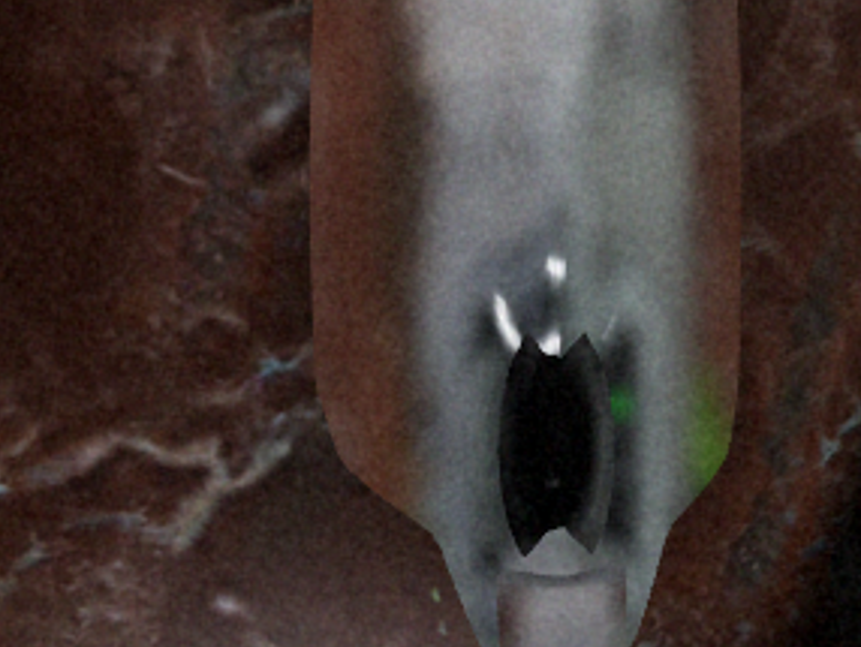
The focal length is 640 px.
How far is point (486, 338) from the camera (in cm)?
6.8
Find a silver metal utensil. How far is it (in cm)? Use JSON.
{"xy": [444, 233], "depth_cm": 6.8}
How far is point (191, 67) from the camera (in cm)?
11.7
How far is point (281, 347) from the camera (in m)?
0.126
